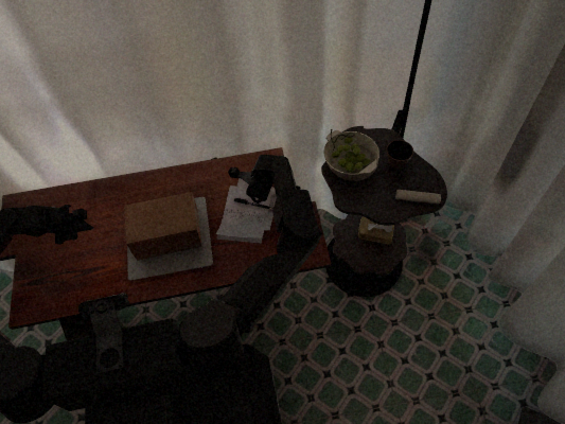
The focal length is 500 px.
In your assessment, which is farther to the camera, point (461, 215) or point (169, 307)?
point (461, 215)

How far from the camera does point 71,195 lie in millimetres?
1763

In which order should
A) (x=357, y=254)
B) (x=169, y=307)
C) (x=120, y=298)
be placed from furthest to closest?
(x=169, y=307) → (x=357, y=254) → (x=120, y=298)

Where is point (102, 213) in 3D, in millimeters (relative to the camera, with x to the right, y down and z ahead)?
(-609, 5, 1717)

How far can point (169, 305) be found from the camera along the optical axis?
2060mm

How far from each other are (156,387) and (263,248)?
634 millimetres

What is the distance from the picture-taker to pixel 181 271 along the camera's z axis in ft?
5.195

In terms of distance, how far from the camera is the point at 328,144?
1582 millimetres

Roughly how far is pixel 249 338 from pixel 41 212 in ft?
3.057

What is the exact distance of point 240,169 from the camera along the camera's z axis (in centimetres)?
179.1

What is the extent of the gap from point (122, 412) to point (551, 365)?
156.5 cm

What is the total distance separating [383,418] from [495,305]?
0.645m

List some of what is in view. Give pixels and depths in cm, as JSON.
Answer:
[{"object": "digital scale", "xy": [173, 263], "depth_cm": 158.0}, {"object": "brown cardboard box", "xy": [157, 219], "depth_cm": 153.3}, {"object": "white paper sheets", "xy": [250, 224], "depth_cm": 166.2}]

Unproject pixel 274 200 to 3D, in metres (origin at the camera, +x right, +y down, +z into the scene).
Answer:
(-0.028, -0.038, 1.709)

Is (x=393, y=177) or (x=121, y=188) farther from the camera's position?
(x=121, y=188)

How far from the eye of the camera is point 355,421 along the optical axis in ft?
5.858

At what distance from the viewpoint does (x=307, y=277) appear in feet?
6.880

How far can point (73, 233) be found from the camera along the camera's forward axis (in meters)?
1.428
